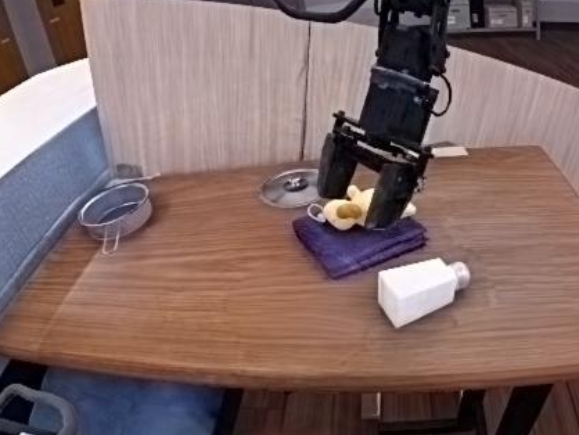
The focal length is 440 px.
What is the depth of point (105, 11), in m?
0.509
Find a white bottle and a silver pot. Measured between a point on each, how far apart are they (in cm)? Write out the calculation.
White bottle: at (406, 297), depth: about 31.1 cm
Silver pot: at (119, 201), depth: about 58.6 cm
Offset in the image plane: about 32.1 cm
Depth offset = 58.6 - 31.1 = 27.5 cm
Distance = sqrt(offset in the image plane^2 + depth offset^2) = sqrt(32.1^2 + 27.5^2) = 42.3 cm
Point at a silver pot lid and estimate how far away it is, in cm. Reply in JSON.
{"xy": [299, 194], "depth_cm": 51.5}
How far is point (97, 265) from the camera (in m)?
0.484
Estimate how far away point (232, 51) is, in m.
0.521
